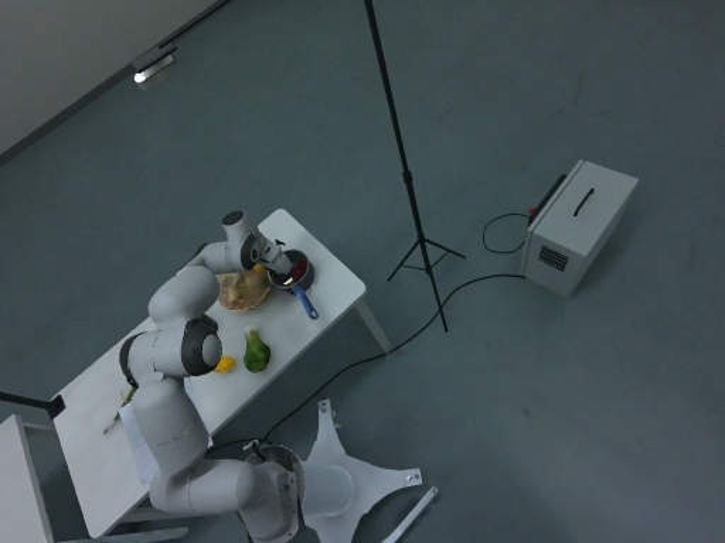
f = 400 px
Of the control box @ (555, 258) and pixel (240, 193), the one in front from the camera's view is the control box @ (555, 258).
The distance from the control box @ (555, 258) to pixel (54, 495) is 2.9 m.
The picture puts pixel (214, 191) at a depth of 3.0 m.
